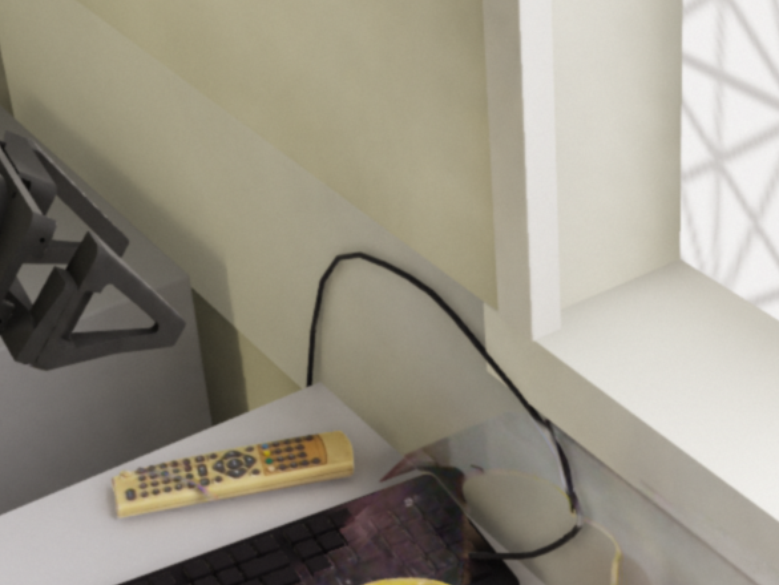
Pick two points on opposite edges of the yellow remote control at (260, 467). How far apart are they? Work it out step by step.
Actual size ≈ 19.2 cm
Endpoints: (114, 494), (351, 451)
Apparent size = √((351 − 114)² + (494 − 451)²) = 241 px
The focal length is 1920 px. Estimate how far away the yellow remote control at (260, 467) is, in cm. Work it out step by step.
Distance from the camera = focal length × actual size / apparent size = 1920 × 19.2 / 241 = 153.0 cm
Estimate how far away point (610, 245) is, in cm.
129.9
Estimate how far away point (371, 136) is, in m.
1.395
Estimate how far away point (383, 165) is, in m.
1.395
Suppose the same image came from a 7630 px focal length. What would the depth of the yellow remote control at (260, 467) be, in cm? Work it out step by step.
Distance from the camera = focal length × actual size / apparent size = 7630 × 19.2 / 241 = 607.9 cm
